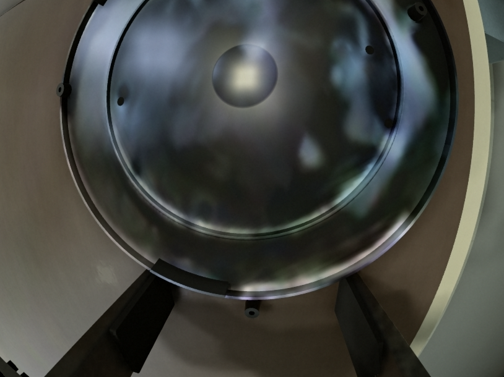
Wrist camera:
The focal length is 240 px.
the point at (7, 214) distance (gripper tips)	0.22 metres
